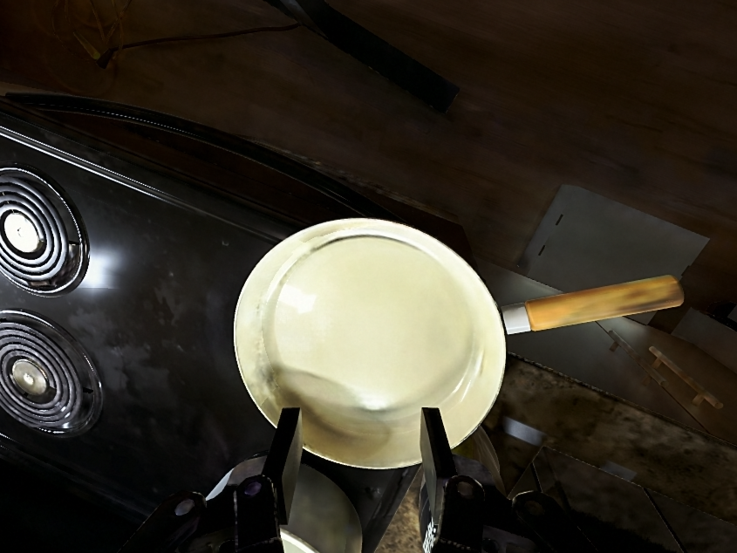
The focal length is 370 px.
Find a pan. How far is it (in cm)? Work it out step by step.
Position in the image: (370, 373)
Edges: (233, 343), (505, 343)
Apparent size = 505 - 233 = 272 px
Real size ≈ 29.7 cm
Distance from the camera = focal length · real size / apparent size = 370 · 29.7 / 272 = 40.4 cm
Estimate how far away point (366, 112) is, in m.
1.221
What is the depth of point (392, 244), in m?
0.397
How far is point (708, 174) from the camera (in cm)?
109.3
